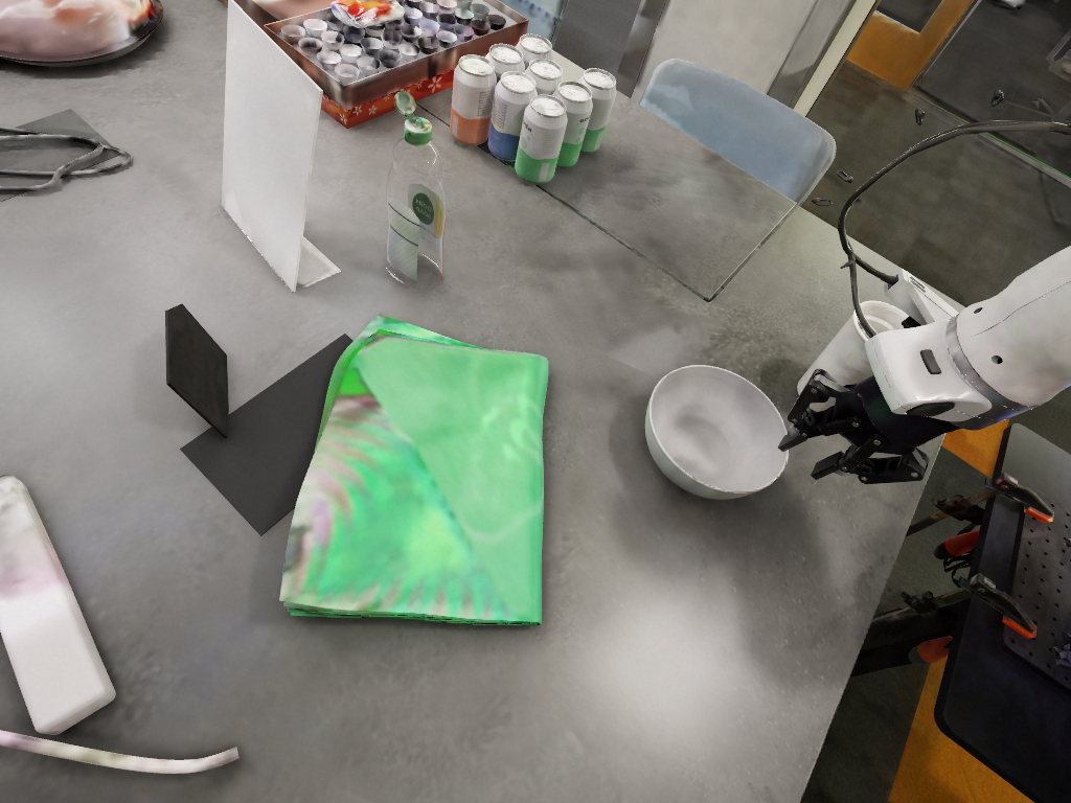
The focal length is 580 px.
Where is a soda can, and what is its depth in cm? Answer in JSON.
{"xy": [549, 113], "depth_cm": 86.4}
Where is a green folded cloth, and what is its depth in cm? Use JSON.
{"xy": [422, 532], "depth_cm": 57.3}
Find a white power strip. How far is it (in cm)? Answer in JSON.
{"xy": [48, 664], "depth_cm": 46.8}
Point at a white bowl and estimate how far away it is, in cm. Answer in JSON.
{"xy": [707, 458], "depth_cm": 72.1}
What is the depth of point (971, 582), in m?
0.809
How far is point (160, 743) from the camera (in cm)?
47.8
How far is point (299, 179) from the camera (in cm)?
65.0
